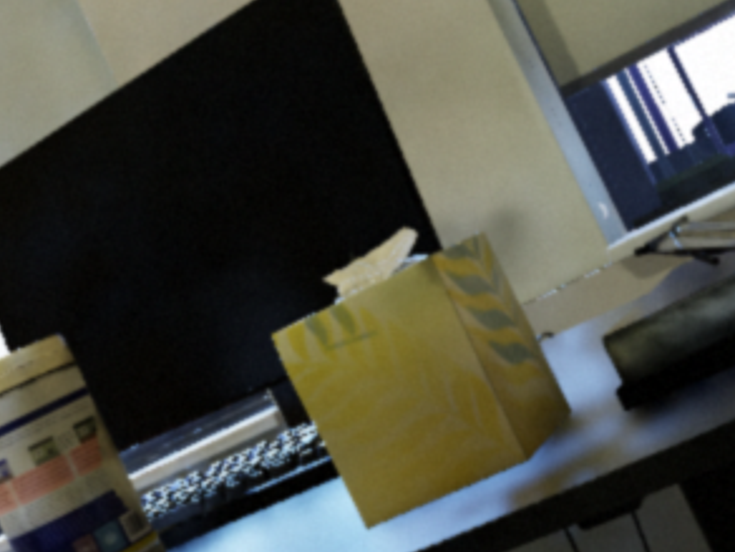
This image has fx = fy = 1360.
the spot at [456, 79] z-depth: 62 inches.
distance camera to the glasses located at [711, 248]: 31 inches.
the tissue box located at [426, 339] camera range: 31 inches.
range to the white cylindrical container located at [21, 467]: 44 inches.
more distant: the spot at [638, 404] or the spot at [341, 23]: The spot at [341, 23].
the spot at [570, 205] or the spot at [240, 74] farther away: The spot at [570, 205].
